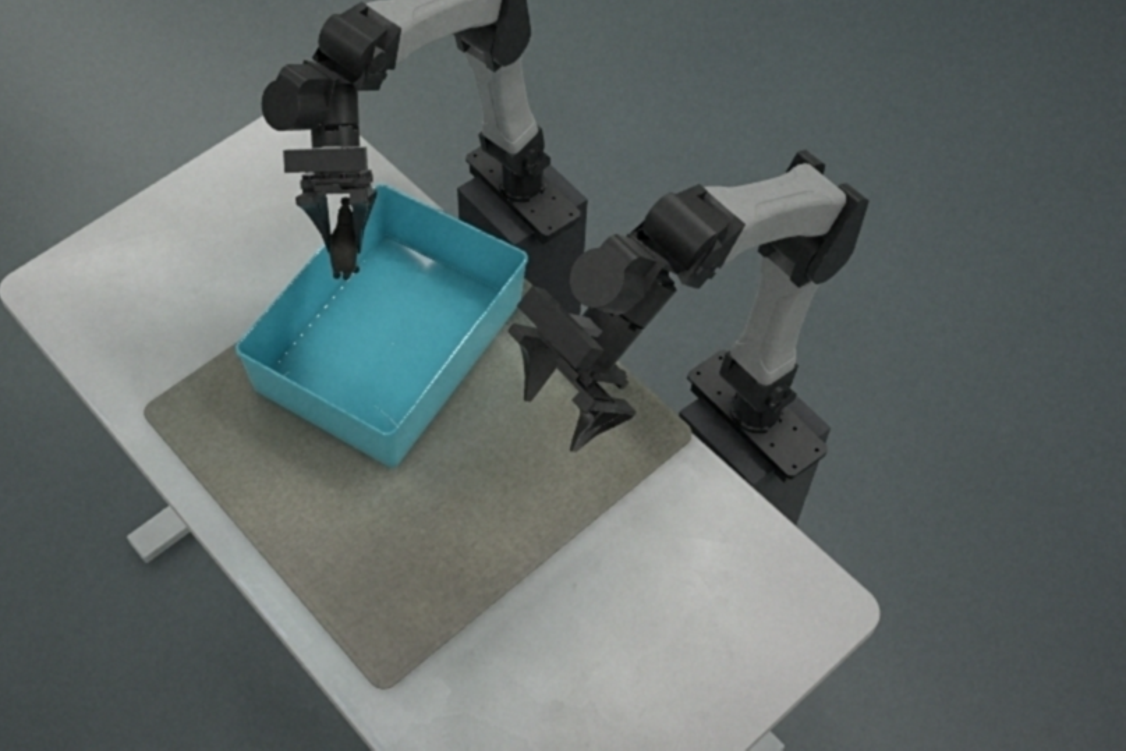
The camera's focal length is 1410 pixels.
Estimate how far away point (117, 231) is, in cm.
198.0
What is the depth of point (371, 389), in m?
1.796
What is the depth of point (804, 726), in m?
2.237
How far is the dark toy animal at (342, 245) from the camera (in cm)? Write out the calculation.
Real size ≈ 9.0 cm
Edge pixels: (339, 209), (345, 279)
Size in pixels = √((345 - 339)² + (279 - 209)²) = 70 px
Distance from the camera = focal length × real size / size in pixels = 1410 × 9.0 / 70 = 181.3 cm
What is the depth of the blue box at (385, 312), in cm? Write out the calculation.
Real size ≈ 32.9 cm
Edge pixels: (306, 419), (456, 219)
Size in pixels = √((456 - 306)² + (419 - 219)²) = 250 px
Distance from the camera = focal length × real size / size in pixels = 1410 × 32.9 / 250 = 185.6 cm
